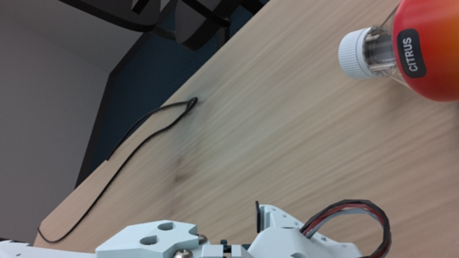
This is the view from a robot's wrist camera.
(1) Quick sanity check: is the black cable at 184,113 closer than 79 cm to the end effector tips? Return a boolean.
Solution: True
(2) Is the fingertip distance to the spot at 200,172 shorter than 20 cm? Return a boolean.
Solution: False
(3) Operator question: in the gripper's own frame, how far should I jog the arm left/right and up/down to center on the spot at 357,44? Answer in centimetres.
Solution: 8.0 cm to the right / 7.6 cm up
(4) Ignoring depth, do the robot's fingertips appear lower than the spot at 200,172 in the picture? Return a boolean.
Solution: True
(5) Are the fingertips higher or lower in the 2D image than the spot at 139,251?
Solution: Higher
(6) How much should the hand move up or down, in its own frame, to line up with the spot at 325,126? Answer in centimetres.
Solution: 1.4 cm up
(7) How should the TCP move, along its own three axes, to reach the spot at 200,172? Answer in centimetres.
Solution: 2.8 cm to the left / 5.7 cm down / 25.4 cm forward
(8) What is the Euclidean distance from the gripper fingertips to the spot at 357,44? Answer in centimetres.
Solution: 13.6 cm
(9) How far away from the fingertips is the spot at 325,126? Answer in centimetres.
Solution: 15.6 cm
